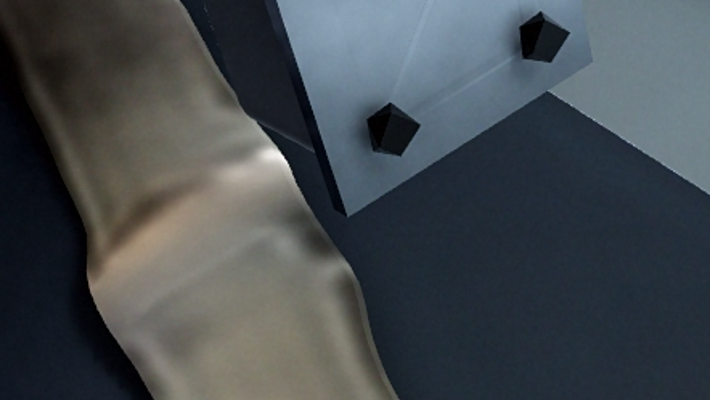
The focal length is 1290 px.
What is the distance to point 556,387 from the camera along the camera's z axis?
18.0 centimetres

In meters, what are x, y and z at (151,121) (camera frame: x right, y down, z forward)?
(-0.031, -0.012, 0.195)

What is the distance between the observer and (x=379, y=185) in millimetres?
104

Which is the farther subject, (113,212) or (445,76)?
(113,212)

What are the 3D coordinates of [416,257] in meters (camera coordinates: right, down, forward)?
(0.009, 0.008, 0.190)

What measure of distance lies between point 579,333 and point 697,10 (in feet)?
3.63

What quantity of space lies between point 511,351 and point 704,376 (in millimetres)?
27

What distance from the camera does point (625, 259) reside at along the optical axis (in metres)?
0.19

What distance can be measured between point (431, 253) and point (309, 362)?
0.03 m

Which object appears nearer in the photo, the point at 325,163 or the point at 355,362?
the point at 325,163

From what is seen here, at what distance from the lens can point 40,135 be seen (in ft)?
0.65

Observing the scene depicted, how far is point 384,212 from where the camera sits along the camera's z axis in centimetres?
19.4

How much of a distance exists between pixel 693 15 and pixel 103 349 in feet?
3.69

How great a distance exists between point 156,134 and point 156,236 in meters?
0.02

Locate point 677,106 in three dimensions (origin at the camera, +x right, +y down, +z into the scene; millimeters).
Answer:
(288, -83, 1172)

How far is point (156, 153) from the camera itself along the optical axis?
19.0 centimetres

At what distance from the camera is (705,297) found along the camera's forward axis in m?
0.19

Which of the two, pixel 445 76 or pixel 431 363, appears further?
pixel 431 363

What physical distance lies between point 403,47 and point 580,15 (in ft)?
0.06

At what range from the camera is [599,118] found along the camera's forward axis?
1.16 m

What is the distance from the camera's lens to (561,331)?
0.607 ft
